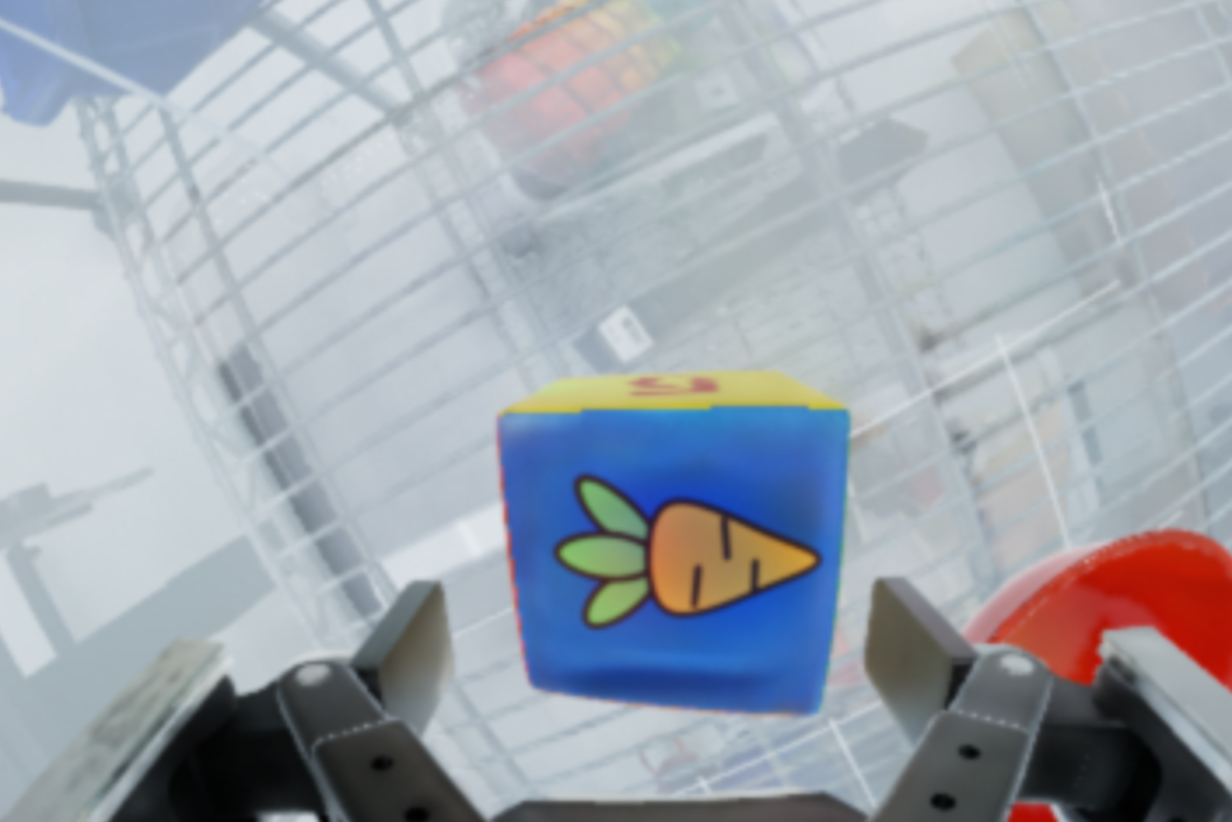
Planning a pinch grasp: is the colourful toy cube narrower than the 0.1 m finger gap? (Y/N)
Y.

